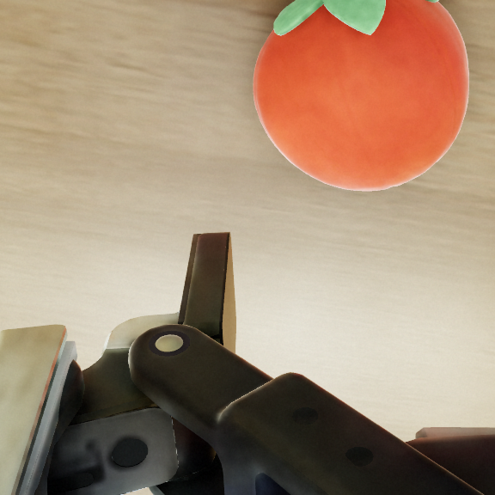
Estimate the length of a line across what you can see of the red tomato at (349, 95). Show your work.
Actual size ≈ 5.1 cm
Endpoints: (253, 95), (468, 95)
Apparent size = 468 - 253 = 215 px
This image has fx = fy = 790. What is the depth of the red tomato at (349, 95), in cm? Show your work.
Depth = focal length × actual size / apparent size = 790 × 5.1 / 215 = 18.7 cm
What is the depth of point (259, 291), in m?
0.275
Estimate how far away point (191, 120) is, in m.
0.234
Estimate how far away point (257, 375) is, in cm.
10.7
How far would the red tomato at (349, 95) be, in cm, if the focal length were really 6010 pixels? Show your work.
Depth = focal length × actual size / apparent size = 6010 × 5.1 / 215 = 142.6 cm
